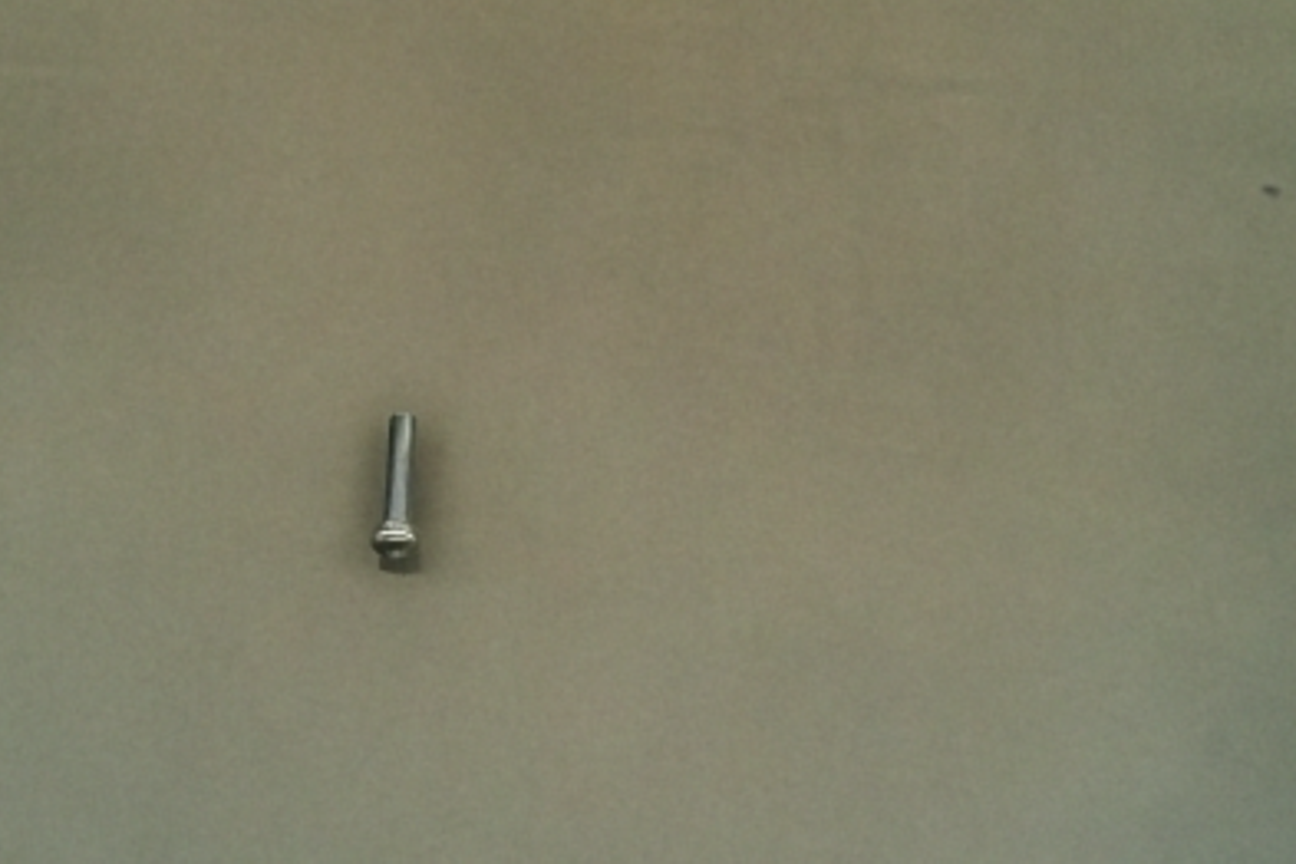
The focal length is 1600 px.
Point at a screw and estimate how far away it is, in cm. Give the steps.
Position in the image: (403, 532)
Edge pixels: (395, 413), (395, 559)
Apparent span = 559 - 413 = 146 px
Real span ~ 2.9 cm
Distance = focal length * real span / apparent span = 1600 * 2.9 / 146 = 31.8 cm
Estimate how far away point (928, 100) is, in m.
0.36
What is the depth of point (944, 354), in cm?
32.7
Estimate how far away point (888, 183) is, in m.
0.35
